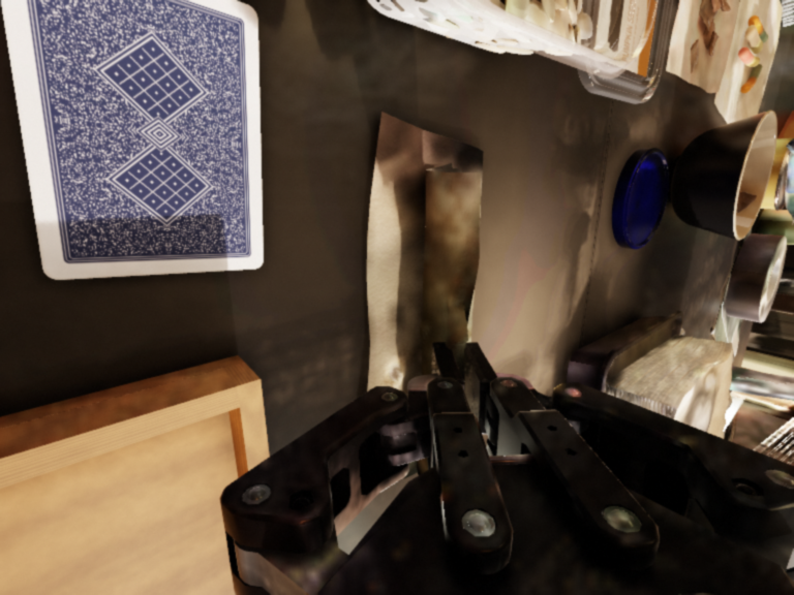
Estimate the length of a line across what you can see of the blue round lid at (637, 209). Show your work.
Real size ≈ 8.5 cm
Edge pixels: (630, 248), (650, 147)
Size in the image = √((650 - 630)² + (248 - 147)²) = 103 px
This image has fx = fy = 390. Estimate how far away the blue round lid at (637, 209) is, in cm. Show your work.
Depth = focal length · real size / size in the image = 390 · 8.5 / 103 = 32.2 cm
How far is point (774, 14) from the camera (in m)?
0.482
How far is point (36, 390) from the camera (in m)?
0.116
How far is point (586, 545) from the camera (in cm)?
7.0
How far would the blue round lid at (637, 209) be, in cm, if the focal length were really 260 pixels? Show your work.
Depth = focal length · real size / size in the image = 260 · 8.5 / 103 = 21.5 cm
